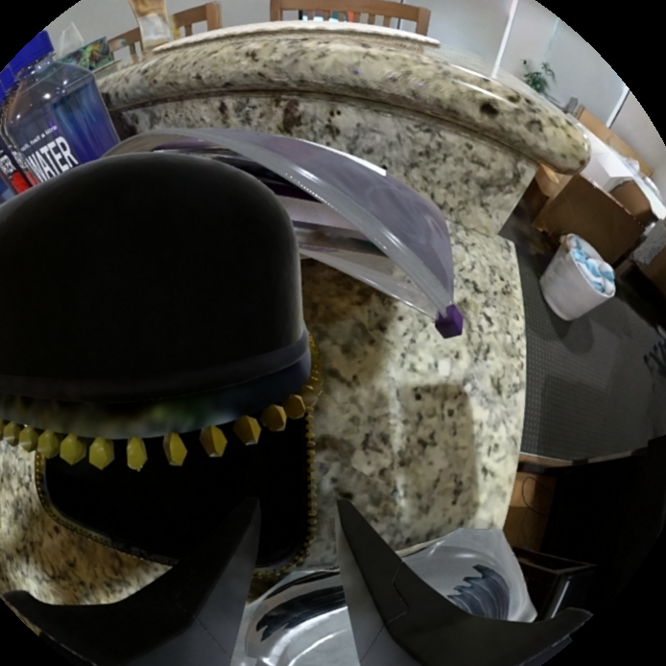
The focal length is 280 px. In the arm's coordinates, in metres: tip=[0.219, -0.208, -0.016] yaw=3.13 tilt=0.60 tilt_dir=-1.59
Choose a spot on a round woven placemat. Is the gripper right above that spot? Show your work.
Round woven placemat: pixel (297, 28)
Where the gripper would land: (299, 499)
Error right in the picture ≈ -0.003 m
Error up in the picture ≈ 0.294 m
Picture right, in the arm's axes = (cos(yaw), sin(yaw)) = (cos(3.13), sin(3.13)) = (-1.000, 0.012)
Picture up, in the arm's axes = (-sin(yaw), cos(yaw)) = (-0.012, -1.000)
Move = error right × picture right + error up × picture up = -0.003 × (-1.000, 0.012) + 0.294 × (-0.012, -1.000) = (-0.001, -0.294) m
Goal = tip + move = (0.219, -0.208) + (-0.001, -0.294) = (0.218, -0.502) m
Distance to move = √((-0.001)² + (-0.294)²) = 0.294 m
Lined up (within 0.02 m)? 0.294 ≥ 0.02, so no
